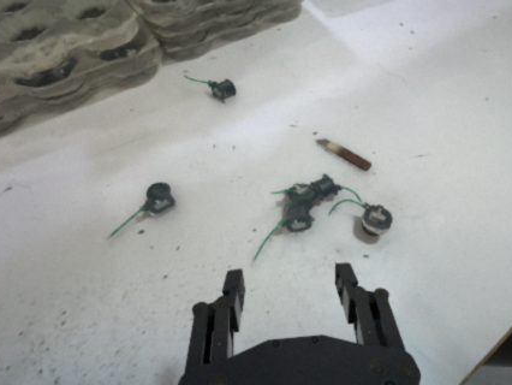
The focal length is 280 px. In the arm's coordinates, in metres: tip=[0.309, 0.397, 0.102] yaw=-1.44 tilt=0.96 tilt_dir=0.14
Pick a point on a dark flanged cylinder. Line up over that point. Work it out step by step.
Dark flanged cylinder: pixel (297, 194)
Going straight down, the gripper lands at: (291, 313)
Gap right in the image ≈ 0.019 m
Gap up in the image ≈ 0.142 m
Image right, in the arm's axes = (cos(yaw), sin(yaw)) = (cos(-1.44), sin(-1.44)) = (0.130, -0.991)
Image up, in the arm's axes = (-sin(yaw), cos(yaw)) = (0.991, 0.130)
Move = gap right × image right + gap up × image up = 0.019 × (0.130, -0.991) + 0.142 × (0.991, 0.130) = (0.143, 0.000) m
Target = tip + move = (0.309, 0.397) + (0.143, 0.000) = (0.452, 0.397) m
Length of the move = √(0.143² + 0.000²) = 0.143 m
Lined up before the move (within 0.02 m)? 0.143 ≥ 0.02, so no
